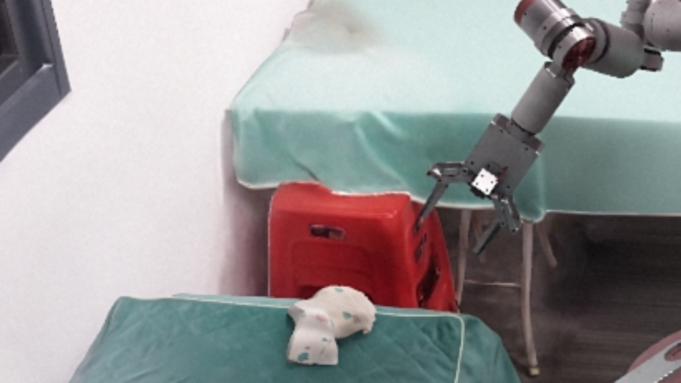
Prompt: How far off is the red plastic stool near x=365, y=247 from whoever took this picture?
Response: From the lens, the red plastic stool near x=365, y=247 is about 2.43 m away.

Prompt: Give the depth of the point at x=97, y=332 relative to the camera.
Response: Looking through the camera, the point at x=97, y=332 is about 2.09 m away.

Prompt: Depth to the point at x=44, y=353, please.
Response: The distance from the camera to the point at x=44, y=353 comes out to 1.93 m.

Prompt: Say whether the point at x=238, y=100 sits closer to the lens than the point at x=645, y=260 does.
Response: yes

Prompt: Distance of the red plastic stool near x=365, y=247 relative to the point at x=645, y=260?
Response: The straight-line distance between the point at x=645, y=260 and the red plastic stool near x=365, y=247 is 1.03 m.

